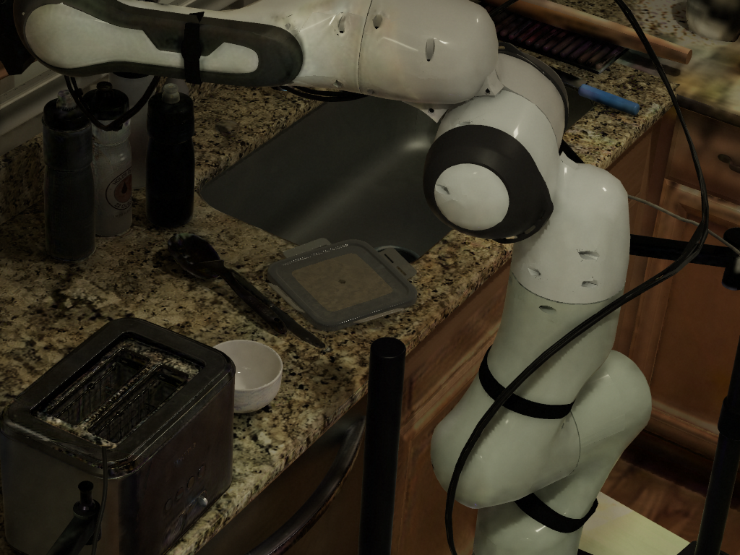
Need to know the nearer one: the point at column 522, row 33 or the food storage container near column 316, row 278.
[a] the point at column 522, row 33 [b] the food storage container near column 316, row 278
b

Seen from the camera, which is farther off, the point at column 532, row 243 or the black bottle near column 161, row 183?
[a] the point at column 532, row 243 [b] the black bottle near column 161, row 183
b

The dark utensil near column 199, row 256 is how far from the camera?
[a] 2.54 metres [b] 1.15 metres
a

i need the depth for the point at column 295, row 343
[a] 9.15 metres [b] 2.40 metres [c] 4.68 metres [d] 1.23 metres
b

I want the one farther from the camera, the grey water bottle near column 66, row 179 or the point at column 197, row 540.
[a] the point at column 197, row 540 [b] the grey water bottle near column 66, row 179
b

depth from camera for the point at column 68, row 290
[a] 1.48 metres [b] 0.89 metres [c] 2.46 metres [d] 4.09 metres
c

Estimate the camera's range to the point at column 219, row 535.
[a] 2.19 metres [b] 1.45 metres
a

